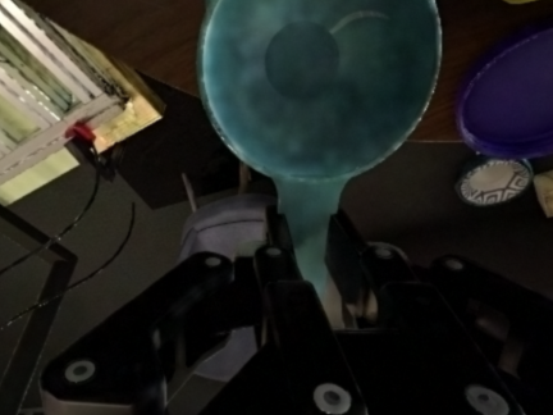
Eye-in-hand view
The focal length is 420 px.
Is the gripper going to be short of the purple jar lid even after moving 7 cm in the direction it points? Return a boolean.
true

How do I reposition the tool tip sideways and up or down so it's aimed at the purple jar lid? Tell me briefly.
Approximately 17.5 cm right and 2.8 cm up.

